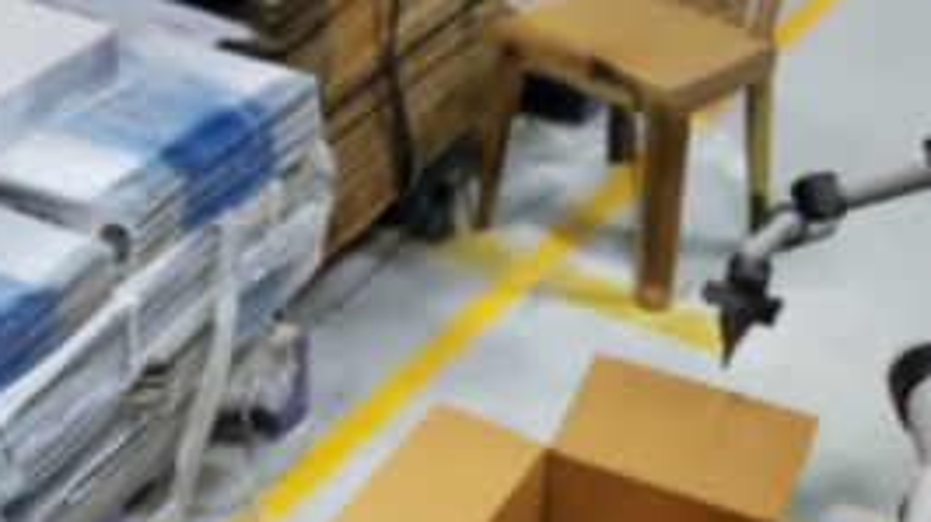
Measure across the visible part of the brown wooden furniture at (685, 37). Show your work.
True size ≈ 44.0 cm
Endpoints: (522, 14), (776, 51)
Apparent size = √((776 − 522)² + (51 − 14)²) = 257 px
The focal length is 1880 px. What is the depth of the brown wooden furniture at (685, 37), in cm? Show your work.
Distance from the camera = focal length × true size / apparent size = 1880 × 44.0 / 257 = 321.9 cm
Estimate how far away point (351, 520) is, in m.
2.285
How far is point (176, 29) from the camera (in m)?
2.901
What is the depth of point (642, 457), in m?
2.419
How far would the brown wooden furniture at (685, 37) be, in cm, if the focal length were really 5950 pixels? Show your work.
Distance from the camera = focal length × true size / apparent size = 5950 × 44.0 / 257 = 1018.7 cm
